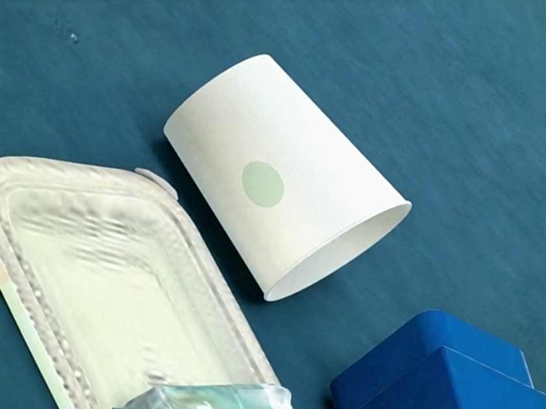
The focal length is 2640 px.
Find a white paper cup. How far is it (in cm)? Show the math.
Location: (277, 154)
Edges: (213, 211), (341, 133)
Apparent span = sqrt((341 - 213)^2 + (211 - 133)^2) = 150 px
Actual span: about 5.9 cm
Distance = focal length * actual span / apparent span = 2640 * 5.9 / 150 = 103.8 cm
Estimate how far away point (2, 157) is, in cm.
96.0
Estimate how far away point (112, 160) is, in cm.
101.6
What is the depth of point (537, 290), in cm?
122.4
